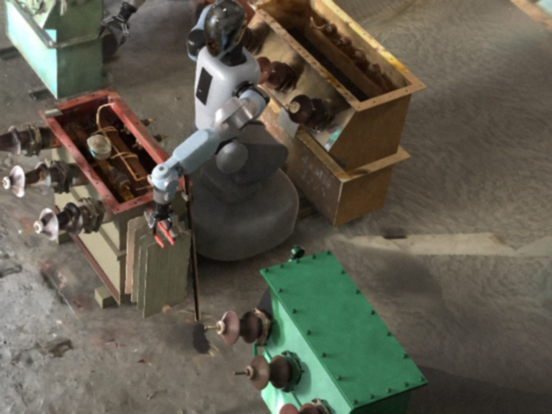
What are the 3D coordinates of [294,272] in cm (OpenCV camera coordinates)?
(6.7, 23.4, 408.7)

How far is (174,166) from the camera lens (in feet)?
13.465

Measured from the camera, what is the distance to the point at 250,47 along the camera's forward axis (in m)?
5.202

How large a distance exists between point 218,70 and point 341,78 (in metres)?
0.818

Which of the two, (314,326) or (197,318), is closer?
(314,326)

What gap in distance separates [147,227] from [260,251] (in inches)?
31.75

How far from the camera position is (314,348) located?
381.1 centimetres

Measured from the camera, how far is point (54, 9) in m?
5.434

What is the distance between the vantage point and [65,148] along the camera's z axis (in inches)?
181.75

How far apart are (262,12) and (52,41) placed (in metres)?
1.105

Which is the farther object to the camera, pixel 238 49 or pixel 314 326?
pixel 238 49

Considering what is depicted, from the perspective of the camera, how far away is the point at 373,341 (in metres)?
3.858

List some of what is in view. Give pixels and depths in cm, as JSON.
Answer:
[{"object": "green transformer tank", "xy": [298, 338], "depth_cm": 394.2}, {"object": "brown rod", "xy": [194, 262], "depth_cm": 470.4}]

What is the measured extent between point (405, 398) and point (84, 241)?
1.771 m

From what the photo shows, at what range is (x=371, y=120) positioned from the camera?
16.167 feet

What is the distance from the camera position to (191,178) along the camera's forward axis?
5154 millimetres

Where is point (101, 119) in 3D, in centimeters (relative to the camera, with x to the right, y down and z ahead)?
(-75.2, -37.7, 489.4)

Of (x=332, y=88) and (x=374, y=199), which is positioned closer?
(x=332, y=88)
